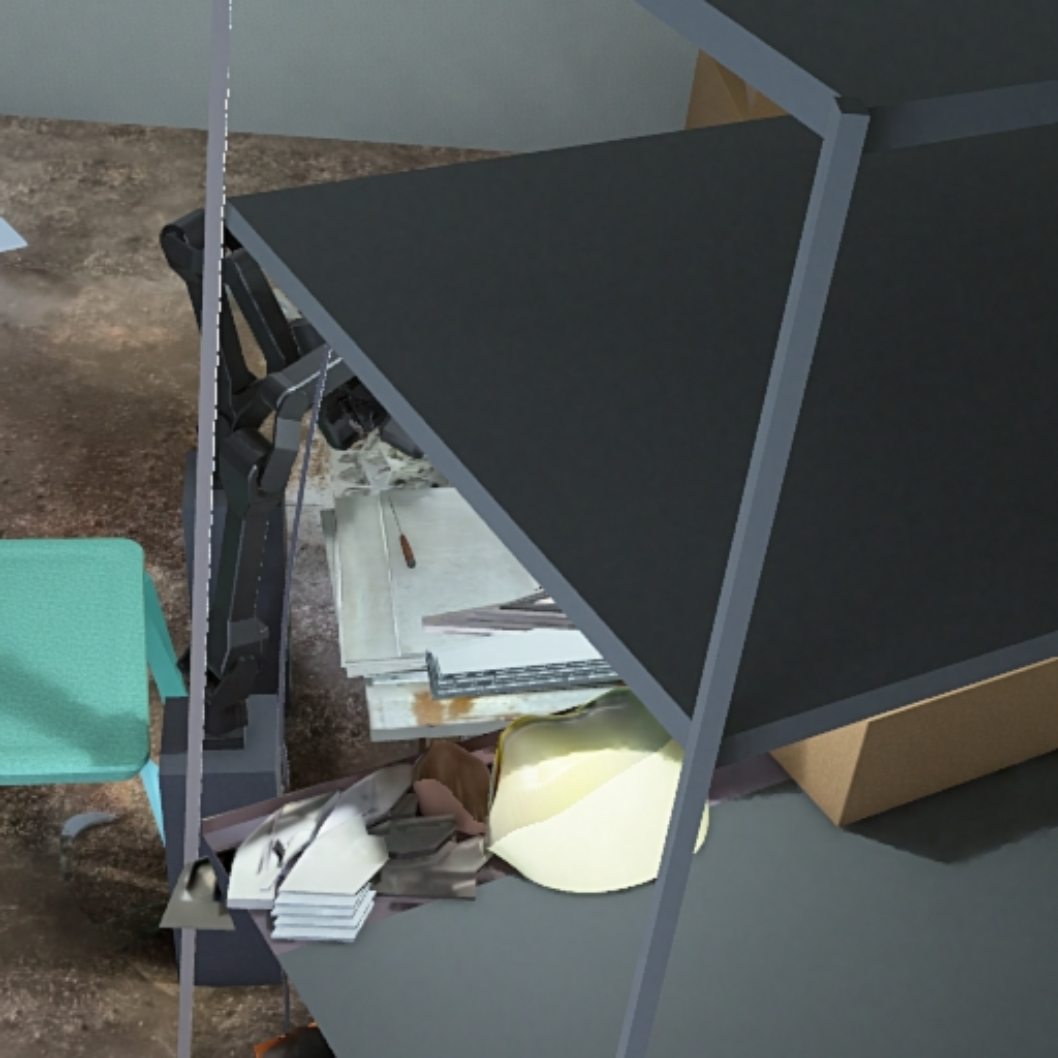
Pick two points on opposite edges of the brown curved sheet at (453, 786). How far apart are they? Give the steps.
Real size ≈ 7.8 cm
Edges: (443, 815), (466, 750)
Apparent size = √((466 − 443)² + (815 − 750)²) = 69 px
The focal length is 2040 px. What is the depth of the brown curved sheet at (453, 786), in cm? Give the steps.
Depth = focal length × real size ÷ apparent size = 2040 × 7.8 ÷ 69 = 230.6 cm
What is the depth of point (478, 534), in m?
2.775
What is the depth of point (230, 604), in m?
2.378
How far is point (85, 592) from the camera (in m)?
2.843
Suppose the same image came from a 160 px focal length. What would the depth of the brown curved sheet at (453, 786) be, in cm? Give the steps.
Depth = focal length × real size ÷ apparent size = 160 × 7.8 ÷ 69 = 18.1 cm
